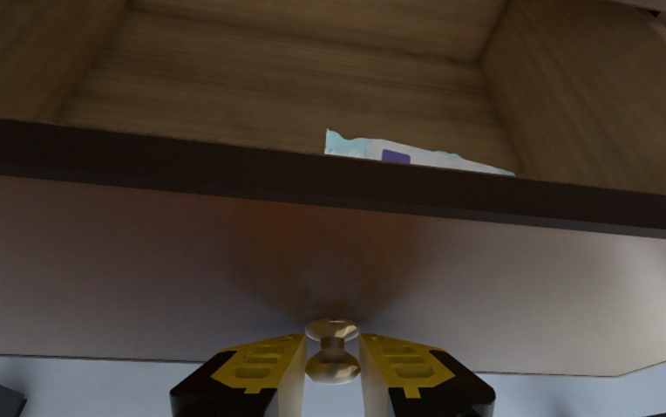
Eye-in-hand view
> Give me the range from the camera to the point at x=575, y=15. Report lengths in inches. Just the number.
10.7
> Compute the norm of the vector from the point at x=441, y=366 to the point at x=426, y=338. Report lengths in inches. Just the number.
2.4
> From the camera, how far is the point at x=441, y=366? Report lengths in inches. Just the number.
4.2
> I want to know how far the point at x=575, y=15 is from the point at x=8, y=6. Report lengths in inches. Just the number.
14.5
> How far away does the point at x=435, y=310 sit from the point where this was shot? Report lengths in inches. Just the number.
5.5
